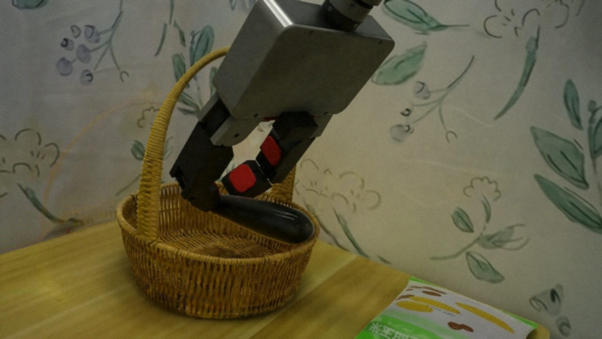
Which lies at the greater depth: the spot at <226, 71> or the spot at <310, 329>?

the spot at <310, 329>

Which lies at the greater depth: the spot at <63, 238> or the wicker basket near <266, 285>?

the spot at <63, 238>

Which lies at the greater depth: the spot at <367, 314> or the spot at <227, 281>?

the spot at <367, 314>

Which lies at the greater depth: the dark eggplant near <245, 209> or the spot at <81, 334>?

the dark eggplant near <245, 209>

